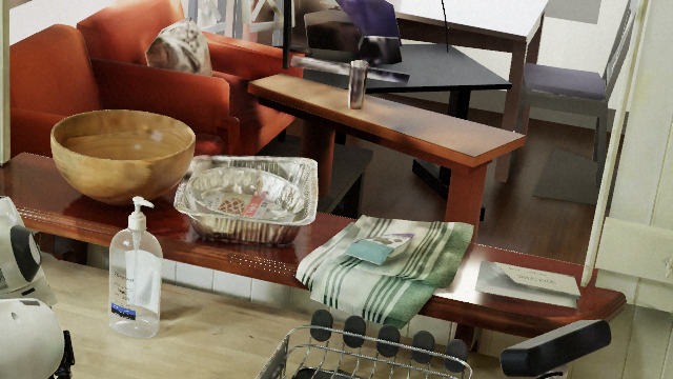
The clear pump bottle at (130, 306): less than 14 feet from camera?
Yes.
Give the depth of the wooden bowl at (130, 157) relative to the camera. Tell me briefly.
About 8.3 feet.
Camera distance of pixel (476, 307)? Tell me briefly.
Maybe 7.1 feet.
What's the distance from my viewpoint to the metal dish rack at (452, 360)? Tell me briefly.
Somewhere near 6.8 feet.
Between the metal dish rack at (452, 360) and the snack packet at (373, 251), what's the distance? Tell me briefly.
About 0.9 feet apart.
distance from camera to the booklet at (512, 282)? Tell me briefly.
About 7.4 feet.
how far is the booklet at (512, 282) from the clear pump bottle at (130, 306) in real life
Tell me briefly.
Approximately 2.3 feet.
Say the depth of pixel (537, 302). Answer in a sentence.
Pixel (537, 302) sits about 7.2 feet away.
